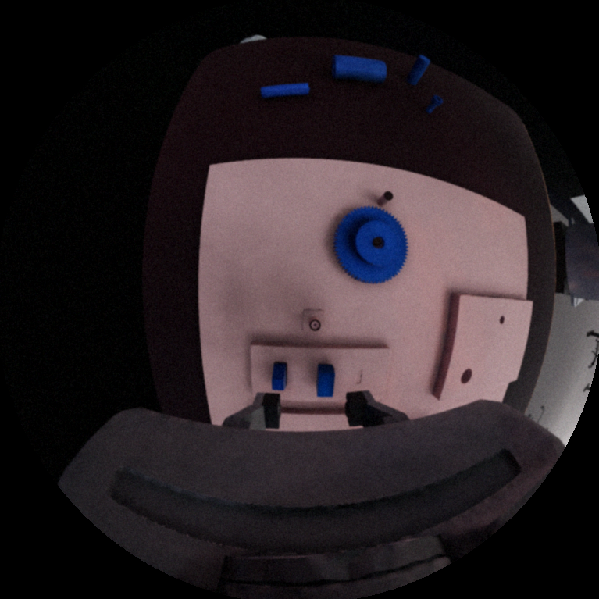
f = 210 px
What's the camera depth reading for point 196,335 (m)? A rough figure will do. Digits only.
Answer:
0.18
If I'm looking through this camera, how far away is the blue large cylinder at 355,69 (m)? A rough figure will do. Digits only.
Answer:
0.12
quick q: the blue thin rod at 278,89 under 0.074 m from the cam? Write 1 for yes and 0 for no.
Answer:
0
Along the viewing direction, how far away is point 373,137 (m)? A rough figure will do. Digits only.
Answer:
0.15
please estimate depth for the blue small block at 279,382
Use m. A rough figure will do. Digits only.
Answer:
0.15
What's the length of the vector from the blue thin rod at 278,89 to the blue small block at 279,382 (m)? A rough figure will do. Digits only.
Answer:
0.28
camera to point 156,194 distance pls
Use m. A rough figure will do. Digits only.
Answer:
0.17
